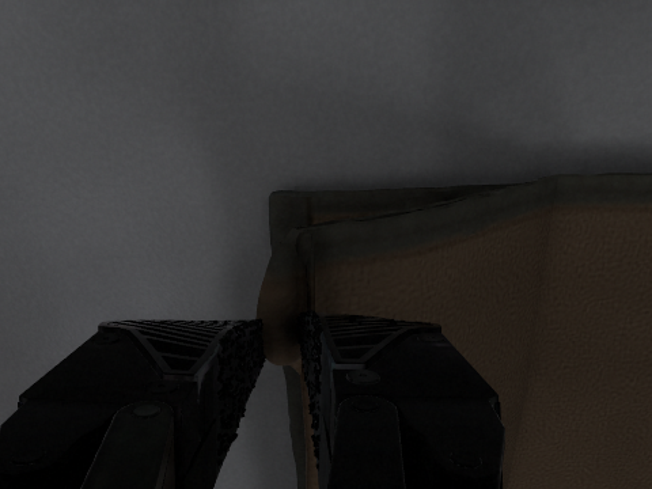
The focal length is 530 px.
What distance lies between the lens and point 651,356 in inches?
8.50

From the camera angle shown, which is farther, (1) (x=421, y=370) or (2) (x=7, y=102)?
(2) (x=7, y=102)

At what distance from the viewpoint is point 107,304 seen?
0.247m

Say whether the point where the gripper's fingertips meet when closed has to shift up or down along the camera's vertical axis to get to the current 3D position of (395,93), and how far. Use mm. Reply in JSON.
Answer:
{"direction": "up", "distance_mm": 78}

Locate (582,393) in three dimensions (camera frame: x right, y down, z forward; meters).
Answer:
(0.107, 0.062, 0.224)

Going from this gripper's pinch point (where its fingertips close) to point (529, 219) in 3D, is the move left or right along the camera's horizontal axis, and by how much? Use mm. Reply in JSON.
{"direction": "right", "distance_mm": 83}

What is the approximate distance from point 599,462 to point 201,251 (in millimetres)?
203

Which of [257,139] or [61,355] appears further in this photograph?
[61,355]

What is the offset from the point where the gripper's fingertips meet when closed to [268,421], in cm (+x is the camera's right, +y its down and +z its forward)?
(-1.8, 6.8, 12.2)

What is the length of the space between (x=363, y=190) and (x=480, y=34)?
0.067m

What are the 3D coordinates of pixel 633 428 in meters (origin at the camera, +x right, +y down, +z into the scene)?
(0.133, 0.080, 0.234)

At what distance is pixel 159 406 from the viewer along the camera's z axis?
0.231 ft

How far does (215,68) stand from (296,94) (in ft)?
0.103

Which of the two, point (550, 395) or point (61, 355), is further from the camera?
point (61, 355)

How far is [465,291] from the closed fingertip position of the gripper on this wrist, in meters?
0.066

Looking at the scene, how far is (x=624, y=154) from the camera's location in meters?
0.194

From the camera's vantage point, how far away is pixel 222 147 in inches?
8.08

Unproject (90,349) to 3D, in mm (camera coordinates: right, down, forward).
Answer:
(-42, 19, 93)

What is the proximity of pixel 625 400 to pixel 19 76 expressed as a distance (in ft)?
0.911

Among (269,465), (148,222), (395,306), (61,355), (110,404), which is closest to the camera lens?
(110,404)

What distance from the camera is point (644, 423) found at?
0.232m

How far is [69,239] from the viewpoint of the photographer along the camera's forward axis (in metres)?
0.232

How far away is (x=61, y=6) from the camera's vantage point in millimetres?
185

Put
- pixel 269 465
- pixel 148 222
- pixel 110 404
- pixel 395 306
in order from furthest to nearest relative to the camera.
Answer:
pixel 269 465, pixel 148 222, pixel 395 306, pixel 110 404

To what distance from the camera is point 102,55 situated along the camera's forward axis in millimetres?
192

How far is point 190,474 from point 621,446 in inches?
8.97

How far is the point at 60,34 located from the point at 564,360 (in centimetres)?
23.3
